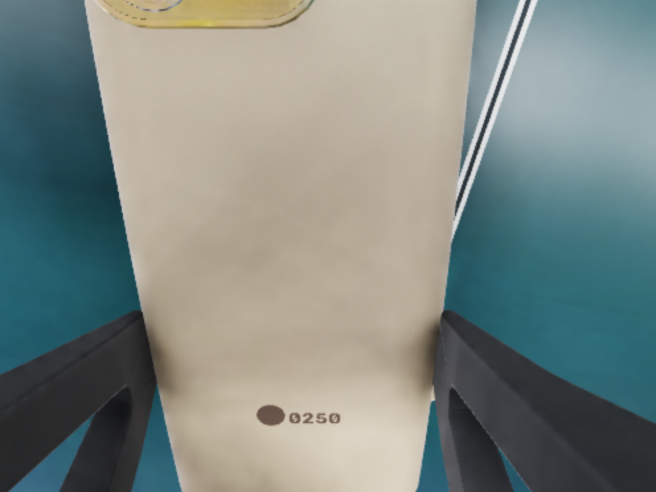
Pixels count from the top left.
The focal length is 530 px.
[request] distance camera the spot at pixel (312, 323)
[millimetres] Format: JSON
[reply] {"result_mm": 91}
[request] Depth of the spot at pixel (220, 286) from the viewer in millimetres? Format: JSON
[reply] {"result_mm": 87}
[request] Give the range difference of the spot at pixel (606, 287) relative to the spot at pixel (201, 397). [millimetres] Format: JSON
[reply] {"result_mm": 36}
[request] Please report the distance between the lens and the spot at pixel (217, 220). [millimetres] Format: JSON
[reply] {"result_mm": 82}
[request] Taking depth into account, what's the distance between the spot at pixel (201, 397) and the spot at pixel (220, 286) in millimetres? Format: JSON
[reply] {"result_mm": 25}
[request] Measure the straight-line distance from the spot at pixel (97, 21) to the spot at pixel (73, 406). [millimetres] Format: JSON
[reply] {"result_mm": 51}
[request] Compute the depth of the spot at pixel (97, 21) in camera coordinates. [millimetres] Format: JSON
[reply] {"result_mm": 69}
